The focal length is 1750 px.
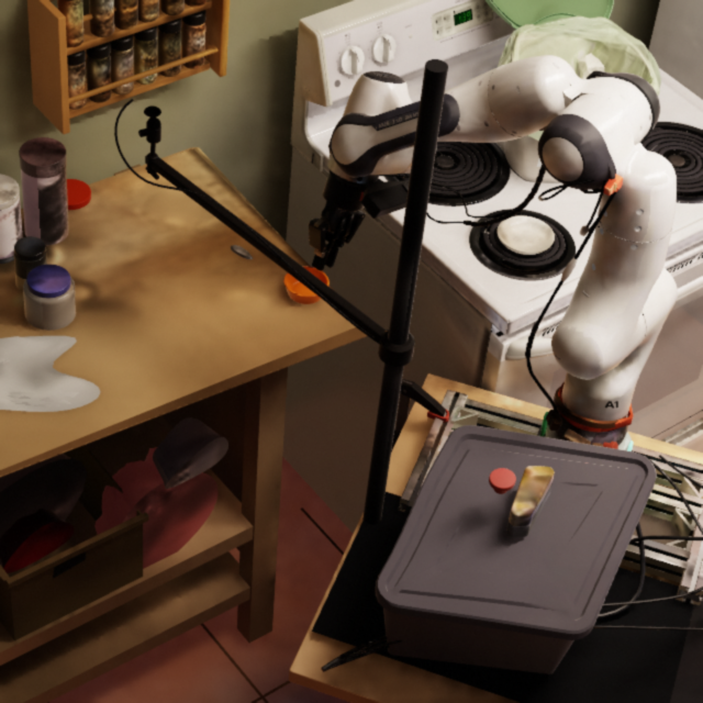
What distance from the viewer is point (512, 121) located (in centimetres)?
256.0

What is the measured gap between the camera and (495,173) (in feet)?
10.69

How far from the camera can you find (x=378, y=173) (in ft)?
9.04

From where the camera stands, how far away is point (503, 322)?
9.802 ft

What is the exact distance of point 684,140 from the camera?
11.068 ft

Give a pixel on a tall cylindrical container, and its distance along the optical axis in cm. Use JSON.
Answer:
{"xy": [49, 222], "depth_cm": 298.9}

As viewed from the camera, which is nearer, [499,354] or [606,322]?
[606,322]

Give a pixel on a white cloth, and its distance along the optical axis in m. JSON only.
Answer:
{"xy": [35, 356], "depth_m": 2.819}

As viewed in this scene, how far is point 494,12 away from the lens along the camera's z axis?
3349mm

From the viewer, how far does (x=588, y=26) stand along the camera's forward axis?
322.8 cm

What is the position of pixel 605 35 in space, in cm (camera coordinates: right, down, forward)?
(46.9, -58.3, 322.2)

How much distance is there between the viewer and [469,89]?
102.27 inches

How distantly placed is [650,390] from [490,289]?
59.4cm

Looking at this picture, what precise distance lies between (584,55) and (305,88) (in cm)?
52.4

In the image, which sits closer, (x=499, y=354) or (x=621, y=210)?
(x=621, y=210)

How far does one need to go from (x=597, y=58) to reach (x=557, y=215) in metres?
0.31

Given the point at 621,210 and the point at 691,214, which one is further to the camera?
the point at 691,214

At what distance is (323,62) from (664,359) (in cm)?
90.1

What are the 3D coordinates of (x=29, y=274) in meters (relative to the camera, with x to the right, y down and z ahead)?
(-0.527, -0.127, 2.854)
